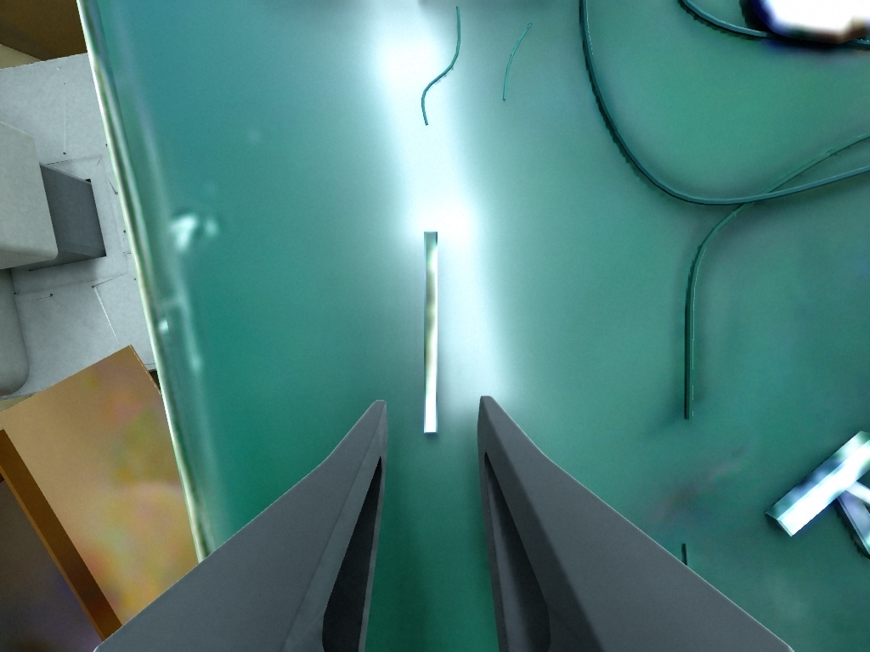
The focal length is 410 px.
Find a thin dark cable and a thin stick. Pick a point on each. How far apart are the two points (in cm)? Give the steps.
Thin dark cable: pixel (775, 36), depth ≈ 15.9 cm
Thin stick: pixel (429, 237), depth ≈ 15.6 cm
Gap in the image plane ≈ 15.5 cm
Depth gap = 15.9 - 15.6 = 0.3 cm
Straight-line distance = √(gap in the image plane² + depth gap²) = √(15.5² + 0.3²) = 15.5 cm
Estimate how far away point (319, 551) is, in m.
0.055
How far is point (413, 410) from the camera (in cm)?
16.3
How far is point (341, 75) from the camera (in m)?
0.159
